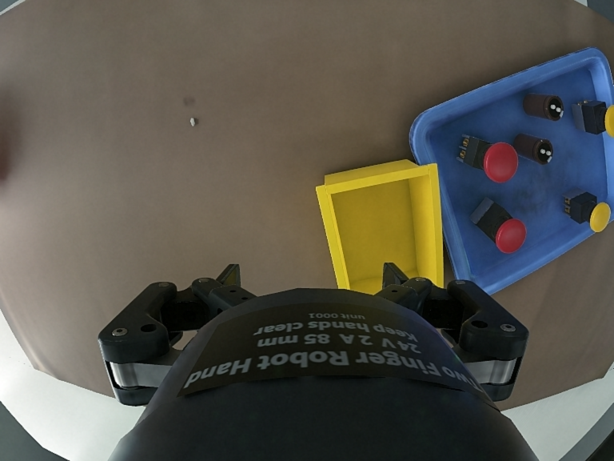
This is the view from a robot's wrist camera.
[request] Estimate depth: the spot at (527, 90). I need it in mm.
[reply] 284
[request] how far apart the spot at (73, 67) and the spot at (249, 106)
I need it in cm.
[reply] 25.2
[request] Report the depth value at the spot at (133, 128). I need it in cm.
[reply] 32.1
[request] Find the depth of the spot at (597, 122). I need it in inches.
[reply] 9.8
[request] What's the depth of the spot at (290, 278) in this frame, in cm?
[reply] 39.9
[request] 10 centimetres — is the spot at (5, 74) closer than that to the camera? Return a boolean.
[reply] False
